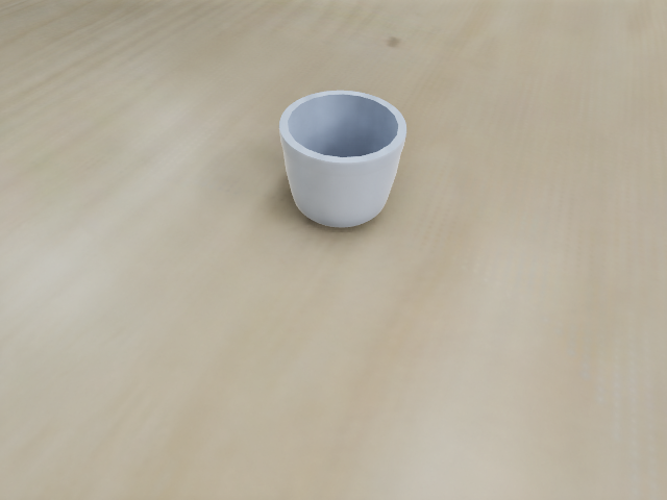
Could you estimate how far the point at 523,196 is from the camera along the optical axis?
0.380 feet

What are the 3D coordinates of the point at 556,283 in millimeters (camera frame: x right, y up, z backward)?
(52, -8, -96)

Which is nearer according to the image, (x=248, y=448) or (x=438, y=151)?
(x=248, y=448)

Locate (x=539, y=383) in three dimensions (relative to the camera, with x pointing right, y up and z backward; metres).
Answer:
(0.040, -0.026, -0.081)

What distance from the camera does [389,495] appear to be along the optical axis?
68mm

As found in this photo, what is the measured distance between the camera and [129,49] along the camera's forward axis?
0.17 m

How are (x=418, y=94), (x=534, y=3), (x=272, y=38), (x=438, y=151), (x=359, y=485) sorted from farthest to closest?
(x=534, y=3) > (x=272, y=38) > (x=418, y=94) > (x=438, y=151) > (x=359, y=485)

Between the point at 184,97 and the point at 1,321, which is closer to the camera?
the point at 1,321

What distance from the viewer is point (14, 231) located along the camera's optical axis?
0.10m

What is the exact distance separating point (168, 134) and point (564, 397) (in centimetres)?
12.6

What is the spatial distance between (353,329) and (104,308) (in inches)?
2.11

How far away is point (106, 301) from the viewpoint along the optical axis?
9.1 cm

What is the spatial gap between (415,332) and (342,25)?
155 mm

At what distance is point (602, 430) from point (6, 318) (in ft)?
0.39

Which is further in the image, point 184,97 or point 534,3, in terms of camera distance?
point 534,3

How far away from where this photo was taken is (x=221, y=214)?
4.28 inches

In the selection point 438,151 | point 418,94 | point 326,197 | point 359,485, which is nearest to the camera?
point 359,485

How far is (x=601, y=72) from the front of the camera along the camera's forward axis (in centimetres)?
16.4

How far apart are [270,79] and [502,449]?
0.453ft

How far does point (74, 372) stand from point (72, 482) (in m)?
0.02

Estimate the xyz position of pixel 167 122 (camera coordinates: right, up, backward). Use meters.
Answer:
(-0.054, 0.041, -0.135)

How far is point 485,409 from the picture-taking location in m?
0.08

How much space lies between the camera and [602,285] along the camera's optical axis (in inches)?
3.79
